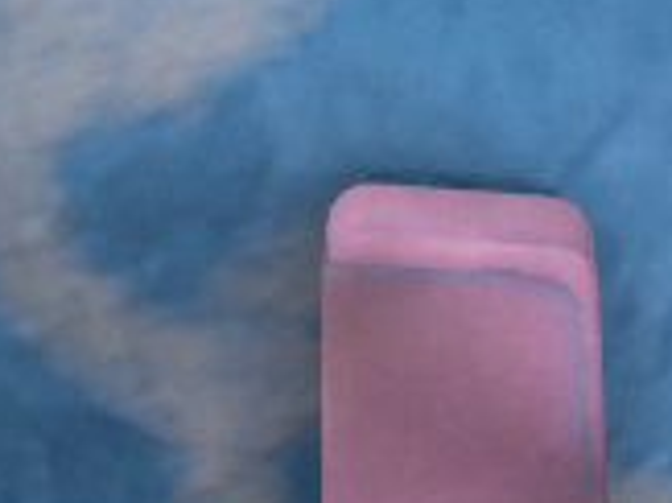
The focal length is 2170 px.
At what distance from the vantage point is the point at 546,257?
0.169m

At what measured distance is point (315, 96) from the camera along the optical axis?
177 millimetres

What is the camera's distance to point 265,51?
175 millimetres

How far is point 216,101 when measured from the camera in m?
0.178

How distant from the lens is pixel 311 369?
0.189 metres

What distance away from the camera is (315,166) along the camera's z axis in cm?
18.0

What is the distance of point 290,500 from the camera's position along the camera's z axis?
0.644 ft

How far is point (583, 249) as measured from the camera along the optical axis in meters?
0.171
